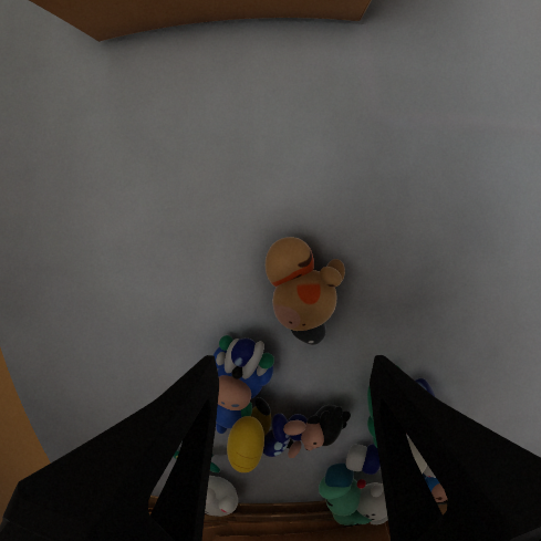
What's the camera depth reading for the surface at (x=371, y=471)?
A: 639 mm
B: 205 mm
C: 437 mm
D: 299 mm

B

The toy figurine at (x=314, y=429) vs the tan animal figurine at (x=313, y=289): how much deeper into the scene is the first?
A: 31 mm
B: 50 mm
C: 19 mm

A

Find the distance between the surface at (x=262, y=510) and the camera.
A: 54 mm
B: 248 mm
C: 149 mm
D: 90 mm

B

